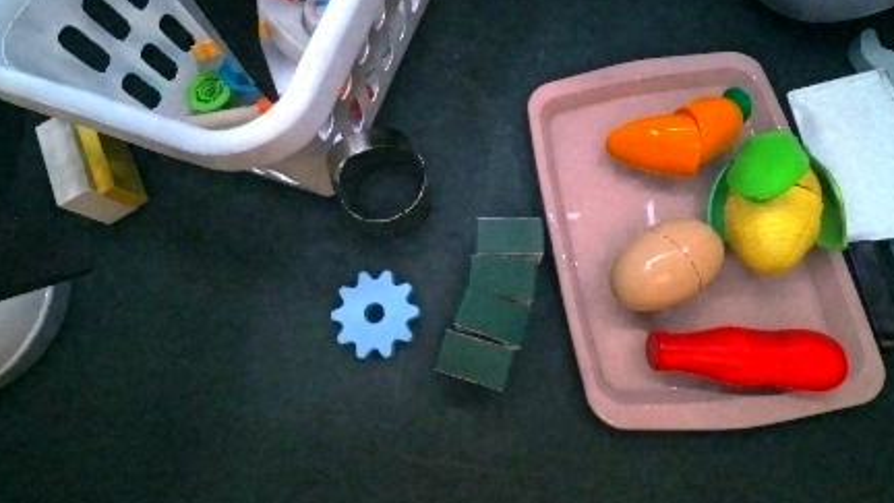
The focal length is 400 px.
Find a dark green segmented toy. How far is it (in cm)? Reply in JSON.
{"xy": [468, 359], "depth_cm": 20.1}
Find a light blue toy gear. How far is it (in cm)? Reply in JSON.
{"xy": [354, 328], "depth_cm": 24.1}
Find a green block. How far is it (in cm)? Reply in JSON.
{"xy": [514, 319], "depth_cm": 20.5}
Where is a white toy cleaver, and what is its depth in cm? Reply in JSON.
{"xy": [874, 148], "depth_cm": 23.2}
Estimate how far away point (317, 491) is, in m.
0.23
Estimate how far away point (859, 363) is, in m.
0.20
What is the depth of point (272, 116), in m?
0.16
